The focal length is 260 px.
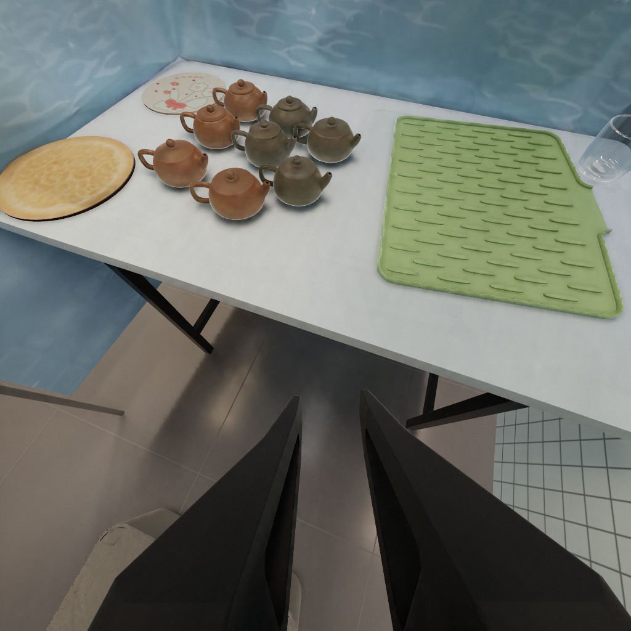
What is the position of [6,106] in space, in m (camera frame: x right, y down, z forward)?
(-0.496, -0.336, 0.421)

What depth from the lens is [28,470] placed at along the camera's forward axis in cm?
88.3

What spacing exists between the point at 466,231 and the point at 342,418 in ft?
2.536

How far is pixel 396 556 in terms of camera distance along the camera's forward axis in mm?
74

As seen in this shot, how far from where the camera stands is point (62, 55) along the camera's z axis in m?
0.452

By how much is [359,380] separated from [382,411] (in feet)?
3.202

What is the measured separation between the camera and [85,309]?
2.109 ft

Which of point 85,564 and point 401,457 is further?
point 85,564

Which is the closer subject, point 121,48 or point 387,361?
point 121,48

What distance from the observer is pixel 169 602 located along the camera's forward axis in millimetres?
35

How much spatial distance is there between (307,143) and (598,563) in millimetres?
744

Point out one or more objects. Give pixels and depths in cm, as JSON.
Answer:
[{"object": "red brown teaware", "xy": [167, 153], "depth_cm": 39.1}, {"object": "round golden mat", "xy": [68, 190], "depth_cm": 41.8}, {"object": "green drying mat", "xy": [443, 214], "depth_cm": 39.4}, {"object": "dark brown teapot lid", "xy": [288, 170], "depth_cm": 37.0}]

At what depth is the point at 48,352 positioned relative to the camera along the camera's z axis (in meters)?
0.597

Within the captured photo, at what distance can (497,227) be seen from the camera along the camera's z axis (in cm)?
38.5

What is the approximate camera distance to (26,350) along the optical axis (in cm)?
55.5

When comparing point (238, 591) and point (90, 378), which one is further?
point (90, 378)

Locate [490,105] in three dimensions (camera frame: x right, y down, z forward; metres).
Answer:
(0.347, -0.416, 0.520)

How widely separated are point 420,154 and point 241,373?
90.3 centimetres
